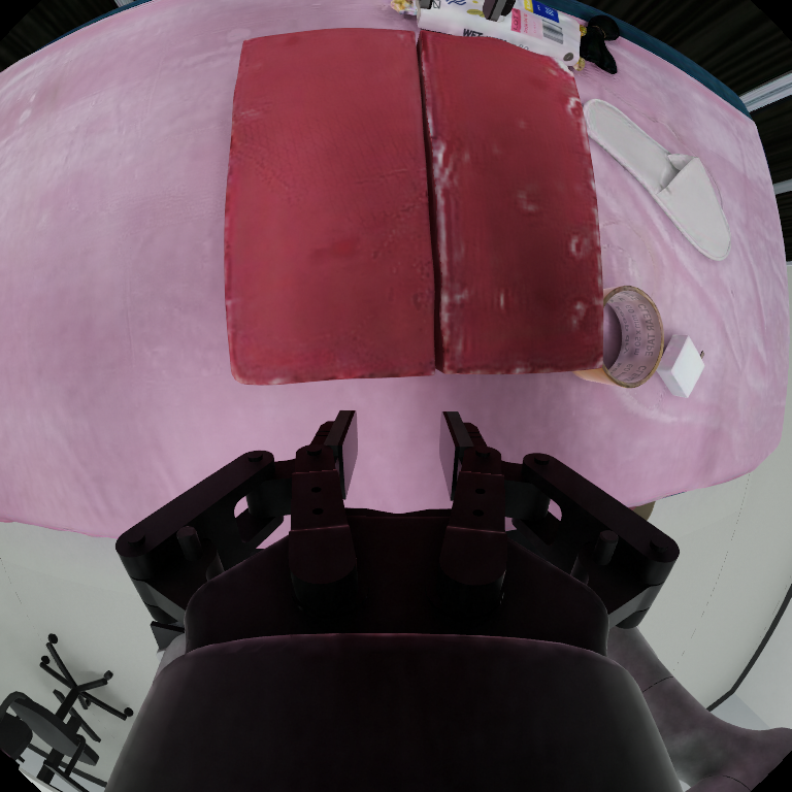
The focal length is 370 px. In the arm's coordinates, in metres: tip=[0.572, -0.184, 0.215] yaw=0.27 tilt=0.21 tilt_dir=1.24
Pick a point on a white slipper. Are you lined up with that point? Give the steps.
White slipper: pixel (671, 191)
Spot straight below the gripper: (376, 389)
Offset right in the image ≈ 0.336 m
Offset up in the image ≈ 0.234 m
Image right, in the arm's axes = (cos(yaw), sin(yaw)) = (cos(0.27), sin(0.27)) = (0.964, 0.267)
Image up, in the arm's axes = (-sin(yaw), cos(yaw)) = (-0.267, 0.964)
Move = offset right · image right + offset up · image up = 0.336 · (0.964, 0.267) + 0.234 · (-0.267, 0.964) = (0.261, 0.315) m
Goal = tip + move = (0.572, -0.184) + (0.261, 0.315) = (0.833, 0.131) m
Length of the move = √(0.261² + 0.315²) = 0.409 m
Lined up (within 0.02 m)? 0.409 ≥ 0.02, so no
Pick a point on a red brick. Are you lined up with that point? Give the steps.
Red brick: pixel (321, 93)
Spot straight below the gripper: (376, 389)
Offset right in the image ≈ -0.042 m
Offset up in the image ≈ 0.194 m
Image right, in the arm's axes = (cos(yaw), sin(yaw)) = (cos(0.27), sin(0.27)) = (0.964, 0.267)
Image up, in the arm's axes = (-sin(yaw), cos(yaw)) = (-0.267, 0.964)
Move = offset right · image right + offset up · image up = -0.042 · (0.964, 0.267) + 0.194 · (-0.267, 0.964) = (-0.092, 0.176) m
Goal = tip + move = (0.572, -0.184) + (-0.092, 0.176) = (0.480, -0.008) m
Length of the move = √((-0.092)² + 0.176²) = 0.199 m
Lined up (within 0.02 m)? 0.199 ≥ 0.02, so no
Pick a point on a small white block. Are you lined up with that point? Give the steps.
Small white block: pixel (681, 366)
Spot straight below the gripper: (376, 389)
Offset right in the image ≈ 0.323 m
Offset up in the image ≈ 0.028 m
Image right, in the arm's axes = (cos(yaw), sin(yaw)) = (cos(0.27), sin(0.27)) = (0.964, 0.267)
Image up, in the arm's axes = (-sin(yaw), cos(yaw)) = (-0.267, 0.964)
Move = offset right · image right + offset up · image up = 0.323 · (0.964, 0.267) + 0.028 · (-0.267, 0.964) = (0.304, 0.113) m
Goal = tip + move = (0.572, -0.184) + (0.304, 0.113) = (0.876, -0.071) m
Length of the move = √(0.304² + 0.113²) = 0.324 m
Lined up (within 0.02 m)? 0.324 ≥ 0.02, so no
